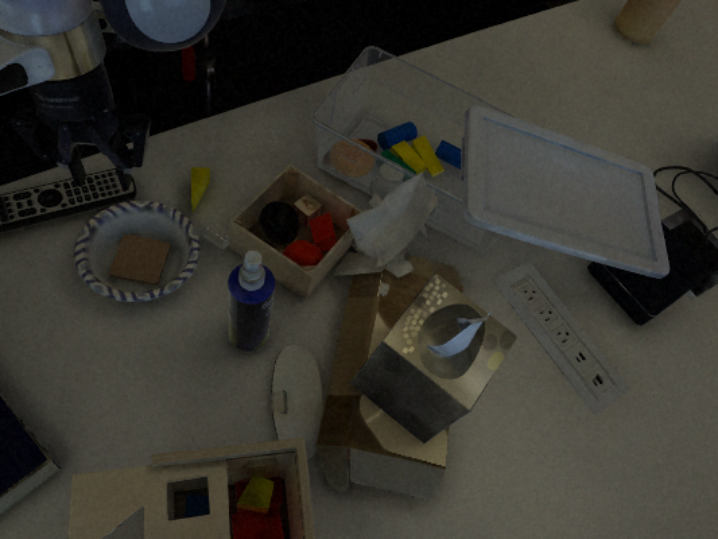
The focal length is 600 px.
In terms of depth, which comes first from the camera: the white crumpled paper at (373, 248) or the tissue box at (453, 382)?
Between the white crumpled paper at (373, 248) and the tissue box at (453, 382), the one more in the foreground is the tissue box.

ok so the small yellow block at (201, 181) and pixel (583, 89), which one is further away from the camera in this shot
Of the small yellow block at (201, 181) and pixel (583, 89), the one farther from the camera is pixel (583, 89).

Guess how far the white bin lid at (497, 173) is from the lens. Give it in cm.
The white bin lid at (497, 173) is at a depth of 82.1 cm.

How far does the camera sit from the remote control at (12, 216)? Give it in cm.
From the viewpoint of this photo, the remote control at (12, 216) is 77.2 cm away.

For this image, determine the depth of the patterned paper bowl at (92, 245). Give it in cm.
The patterned paper bowl at (92, 245) lies at roughly 77.1 cm from the camera.

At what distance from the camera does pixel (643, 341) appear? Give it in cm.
The camera's distance to pixel (643, 341) comes out to 88.3 cm.

